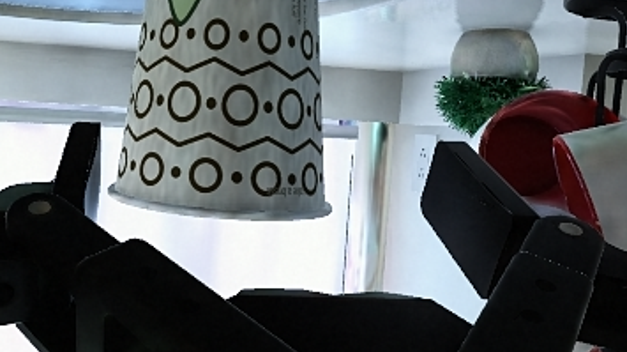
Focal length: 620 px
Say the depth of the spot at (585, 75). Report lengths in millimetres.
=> 932 millimetres
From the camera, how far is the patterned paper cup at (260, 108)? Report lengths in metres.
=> 0.214 metres
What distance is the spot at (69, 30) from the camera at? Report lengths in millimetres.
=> 847 millimetres
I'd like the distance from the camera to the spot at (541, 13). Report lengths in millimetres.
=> 634 millimetres
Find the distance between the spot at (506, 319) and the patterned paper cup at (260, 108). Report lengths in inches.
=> 5.2 inches
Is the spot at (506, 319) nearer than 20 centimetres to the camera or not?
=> Yes
